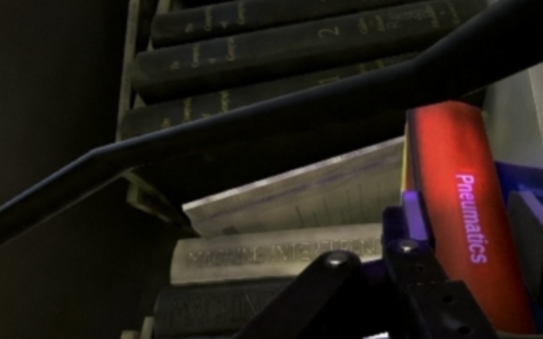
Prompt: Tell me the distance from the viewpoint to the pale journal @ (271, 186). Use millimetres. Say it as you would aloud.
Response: three hundred sixty millimetres

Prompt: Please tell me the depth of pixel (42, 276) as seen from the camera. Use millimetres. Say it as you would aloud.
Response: four hundred eighteen millimetres

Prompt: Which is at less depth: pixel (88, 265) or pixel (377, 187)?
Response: pixel (377, 187)

